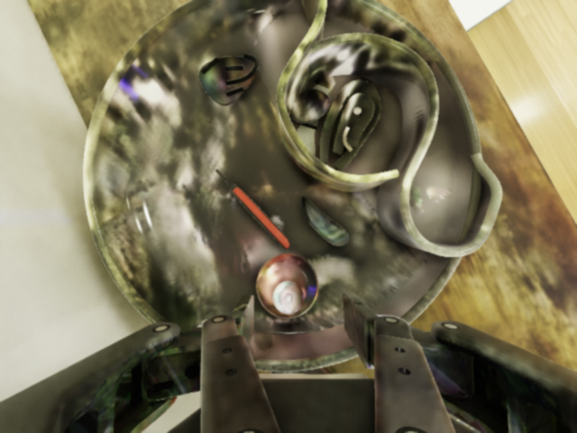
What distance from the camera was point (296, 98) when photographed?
18.4 centimetres

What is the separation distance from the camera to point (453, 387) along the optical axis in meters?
0.073

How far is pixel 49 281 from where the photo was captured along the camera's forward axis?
4.92 inches

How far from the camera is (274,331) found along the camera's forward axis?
163 mm

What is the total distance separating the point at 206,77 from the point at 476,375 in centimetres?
24.1

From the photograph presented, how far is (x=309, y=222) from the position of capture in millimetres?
178

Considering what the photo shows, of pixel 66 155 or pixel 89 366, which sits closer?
pixel 89 366

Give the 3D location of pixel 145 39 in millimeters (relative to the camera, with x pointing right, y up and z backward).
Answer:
(-102, 126, -156)

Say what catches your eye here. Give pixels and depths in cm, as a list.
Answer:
- round stepped knob (282, 277): 16.0 cm

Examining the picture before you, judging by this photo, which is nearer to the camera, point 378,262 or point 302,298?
point 302,298

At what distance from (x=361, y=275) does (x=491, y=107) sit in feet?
0.612

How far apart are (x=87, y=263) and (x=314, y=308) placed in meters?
0.164

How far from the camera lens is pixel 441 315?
188 mm

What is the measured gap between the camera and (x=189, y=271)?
0.576 feet

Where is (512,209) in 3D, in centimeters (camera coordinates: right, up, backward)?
(19.2, 0.6, -18.8)

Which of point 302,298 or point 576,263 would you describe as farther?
point 576,263

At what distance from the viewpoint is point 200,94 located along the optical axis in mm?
187

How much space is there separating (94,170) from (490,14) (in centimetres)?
151.2
